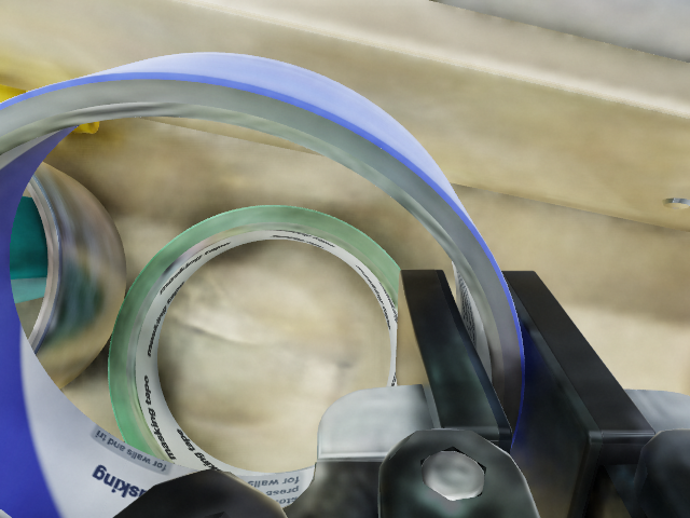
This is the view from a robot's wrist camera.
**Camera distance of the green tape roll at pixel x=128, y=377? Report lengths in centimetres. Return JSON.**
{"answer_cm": 14.1}

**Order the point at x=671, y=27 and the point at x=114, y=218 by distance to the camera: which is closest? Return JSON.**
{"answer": "point at x=671, y=27"}

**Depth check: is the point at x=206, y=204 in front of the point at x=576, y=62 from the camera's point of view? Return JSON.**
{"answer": false}

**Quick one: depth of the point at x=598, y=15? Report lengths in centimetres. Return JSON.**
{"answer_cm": 9.6}

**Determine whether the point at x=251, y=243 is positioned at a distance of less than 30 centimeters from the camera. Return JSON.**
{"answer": true}

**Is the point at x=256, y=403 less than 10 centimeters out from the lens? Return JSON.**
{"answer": false}

